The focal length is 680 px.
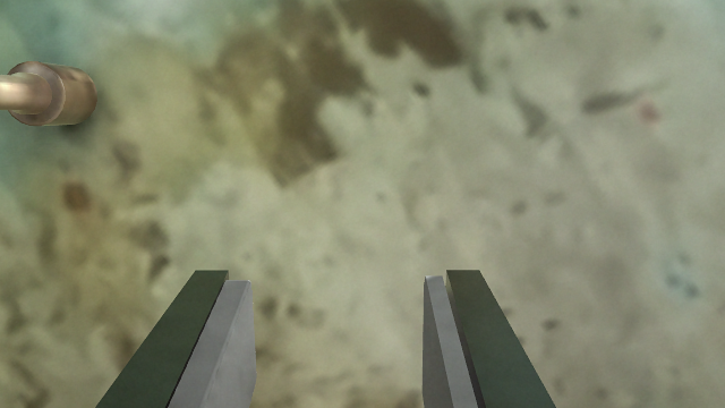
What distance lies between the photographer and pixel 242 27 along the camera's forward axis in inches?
6.30

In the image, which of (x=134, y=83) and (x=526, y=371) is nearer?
(x=526, y=371)

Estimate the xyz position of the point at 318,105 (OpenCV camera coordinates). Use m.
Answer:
(-0.010, -0.023, 0.162)

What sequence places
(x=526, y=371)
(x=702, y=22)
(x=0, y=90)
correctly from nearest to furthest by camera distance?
(x=526, y=371)
(x=0, y=90)
(x=702, y=22)

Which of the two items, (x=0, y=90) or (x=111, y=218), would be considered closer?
(x=0, y=90)

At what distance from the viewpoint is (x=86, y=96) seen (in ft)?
0.516

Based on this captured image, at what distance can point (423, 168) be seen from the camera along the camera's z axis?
16.3cm

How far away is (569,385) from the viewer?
169 millimetres

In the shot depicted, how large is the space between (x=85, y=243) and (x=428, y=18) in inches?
3.91

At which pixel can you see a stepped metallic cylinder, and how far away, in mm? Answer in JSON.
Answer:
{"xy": [47, 88], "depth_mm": 144}

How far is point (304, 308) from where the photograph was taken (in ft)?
0.555

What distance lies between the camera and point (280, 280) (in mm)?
168

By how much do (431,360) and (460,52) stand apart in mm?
100

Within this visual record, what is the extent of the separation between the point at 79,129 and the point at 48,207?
2.1cm

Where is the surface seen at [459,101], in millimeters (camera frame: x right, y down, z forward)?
(23, -24, 161)

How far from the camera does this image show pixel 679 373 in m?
0.168

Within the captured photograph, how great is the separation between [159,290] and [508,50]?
0.102 metres

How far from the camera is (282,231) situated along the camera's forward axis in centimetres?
16.7
